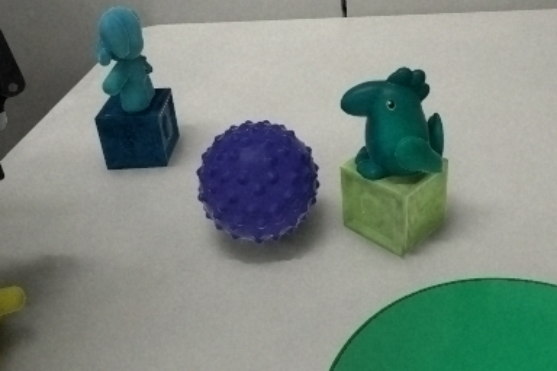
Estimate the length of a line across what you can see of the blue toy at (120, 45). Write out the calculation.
Real size ≈ 8.9 cm
Endpoints: (114, 7), (133, 112)
Apparent size = √((133 - 114)² + (112 - 7)²) = 107 px
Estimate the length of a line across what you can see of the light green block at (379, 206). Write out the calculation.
Real size ≈ 7.4 cm
Endpoints: (342, 205), (446, 208)
Apparent size = √((446 - 342)² + (208 - 205)²) = 104 px
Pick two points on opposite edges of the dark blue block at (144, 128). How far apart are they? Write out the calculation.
Real size ≈ 7.7 cm
Endpoints: (97, 133), (178, 126)
Apparent size = √((178 - 97)² + (133 - 126)²) = 81 px
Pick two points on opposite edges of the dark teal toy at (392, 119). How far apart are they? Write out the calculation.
Real size ≈ 6.6 cm
Endpoints: (383, 79), (406, 176)
Apparent size = √((406 - 383)² + (176 - 79)²) = 100 px
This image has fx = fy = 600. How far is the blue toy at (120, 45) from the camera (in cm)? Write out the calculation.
Distance = focal length × real size / apparent size = 600 × 8.9 / 107 = 49.9 cm
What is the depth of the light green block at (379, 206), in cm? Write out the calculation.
Distance = focal length × real size / apparent size = 600 × 7.4 / 104 = 42.7 cm
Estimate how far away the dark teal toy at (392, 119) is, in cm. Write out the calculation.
Distance = focal length × real size / apparent size = 600 × 6.6 / 100 = 39.6 cm
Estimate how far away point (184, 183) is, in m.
0.503
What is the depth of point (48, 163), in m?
0.549
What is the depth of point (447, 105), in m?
0.595
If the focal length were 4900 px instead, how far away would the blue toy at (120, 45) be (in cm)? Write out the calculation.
Distance = focal length × real size / apparent size = 4900 × 8.9 / 107 = 407.6 cm
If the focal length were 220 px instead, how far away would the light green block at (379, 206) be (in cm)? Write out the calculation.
Distance = focal length × real size / apparent size = 220 × 7.4 / 104 = 15.7 cm
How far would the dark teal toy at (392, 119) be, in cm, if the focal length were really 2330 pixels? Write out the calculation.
Distance = focal length × real size / apparent size = 2330 × 6.6 / 100 = 153.8 cm
